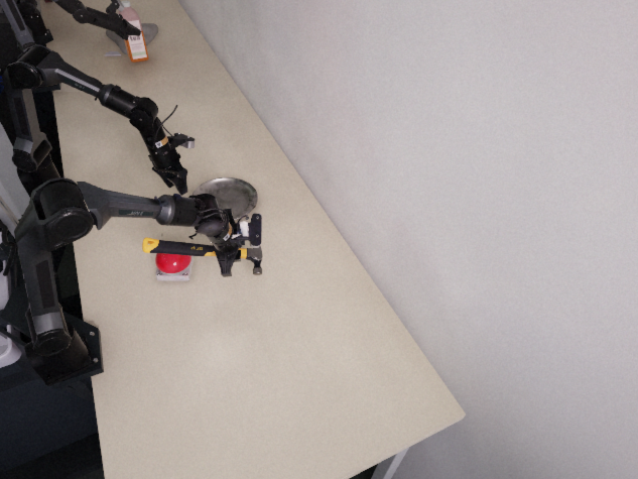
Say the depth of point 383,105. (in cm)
91.2cm

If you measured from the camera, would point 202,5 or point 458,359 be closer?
Point 458,359

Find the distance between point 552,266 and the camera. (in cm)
63.3cm

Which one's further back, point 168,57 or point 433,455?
Point 168,57

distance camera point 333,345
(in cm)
104.8cm

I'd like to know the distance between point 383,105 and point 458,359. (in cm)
54.8cm

